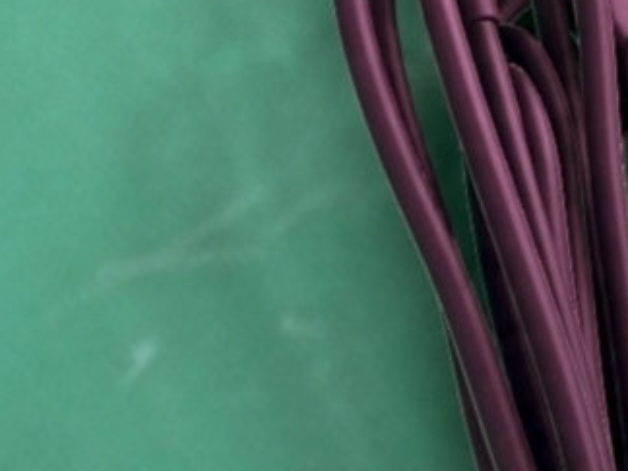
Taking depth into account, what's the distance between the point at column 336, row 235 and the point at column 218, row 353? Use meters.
0.020
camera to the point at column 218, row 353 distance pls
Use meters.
0.152
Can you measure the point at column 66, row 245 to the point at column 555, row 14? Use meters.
0.065
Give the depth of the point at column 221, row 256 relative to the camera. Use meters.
0.157
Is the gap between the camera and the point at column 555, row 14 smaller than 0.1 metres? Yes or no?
No
